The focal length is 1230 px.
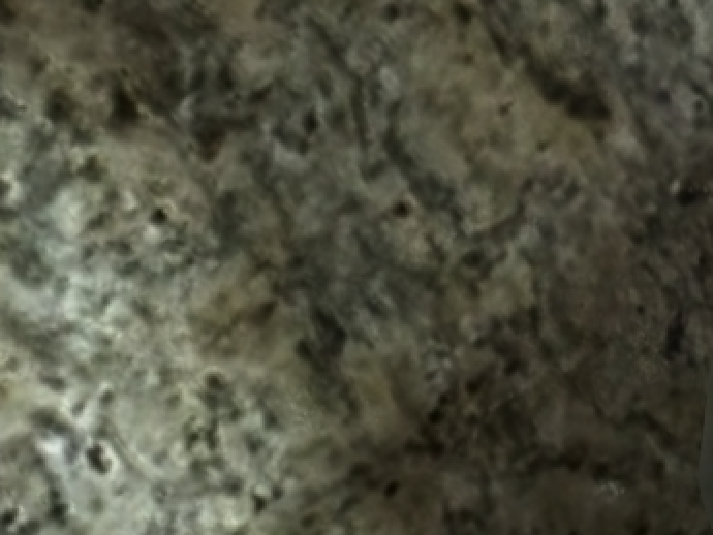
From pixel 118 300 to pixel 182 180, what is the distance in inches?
1.35

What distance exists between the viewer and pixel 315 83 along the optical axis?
1.065 ft

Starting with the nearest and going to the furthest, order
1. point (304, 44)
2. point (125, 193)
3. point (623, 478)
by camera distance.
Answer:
point (125, 193)
point (304, 44)
point (623, 478)

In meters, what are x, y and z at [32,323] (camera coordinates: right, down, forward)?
(-0.078, 0.013, 0.293)

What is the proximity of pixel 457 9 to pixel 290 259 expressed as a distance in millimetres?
86

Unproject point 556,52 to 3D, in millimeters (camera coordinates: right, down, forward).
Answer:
(57, -62, 353)

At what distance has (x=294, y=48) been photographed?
0.323 meters

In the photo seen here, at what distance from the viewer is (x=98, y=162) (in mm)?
302

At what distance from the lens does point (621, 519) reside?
0.351 meters

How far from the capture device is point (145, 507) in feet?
0.987

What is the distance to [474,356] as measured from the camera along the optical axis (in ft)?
1.106

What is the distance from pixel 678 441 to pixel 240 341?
0.447ft

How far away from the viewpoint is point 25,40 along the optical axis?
29.7 cm

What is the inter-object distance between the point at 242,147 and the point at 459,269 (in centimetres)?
6.9

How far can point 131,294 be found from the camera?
0.994ft

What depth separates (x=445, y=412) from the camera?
333mm

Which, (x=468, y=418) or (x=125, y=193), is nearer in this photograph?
(x=125, y=193)

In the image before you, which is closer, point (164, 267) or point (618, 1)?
point (164, 267)

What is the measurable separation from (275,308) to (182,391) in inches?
1.26

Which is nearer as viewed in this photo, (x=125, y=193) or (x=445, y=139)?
(x=125, y=193)

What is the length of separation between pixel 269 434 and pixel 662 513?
122 millimetres

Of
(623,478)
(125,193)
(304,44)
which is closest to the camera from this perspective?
(125,193)

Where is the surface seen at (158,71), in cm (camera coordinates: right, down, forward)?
(-5.0, -4.9, 30.9)
